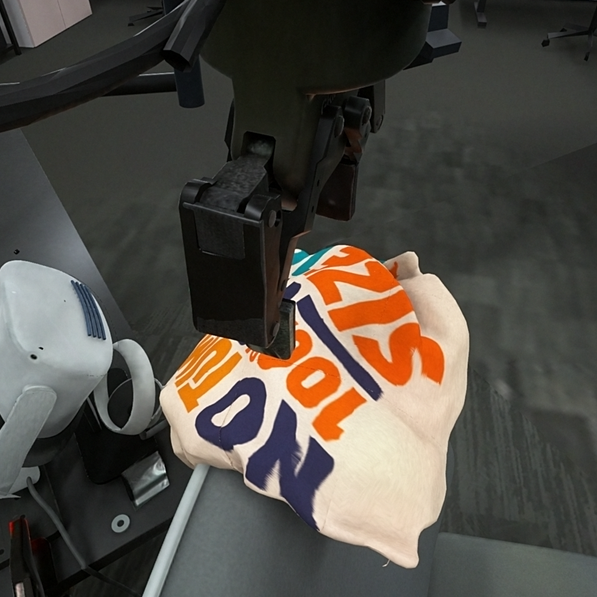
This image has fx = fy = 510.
* **distance between the point at [368, 583] and the shiny silver rectangle at [137, 475]:** 32 cm
* **nearest to cam (the shiny silver rectangle at [137, 475]|the point at [368, 583]):** the point at [368, 583]
* **the controller at [139, 408] distance from viewpoint:** 50 cm
* **excess range of the point at [80, 567] relative to the point at [201, 516]:** 25 cm
* **the point at [350, 109] depth (from camera):** 18 cm
* **the point at [59, 484] camera range:** 58 cm
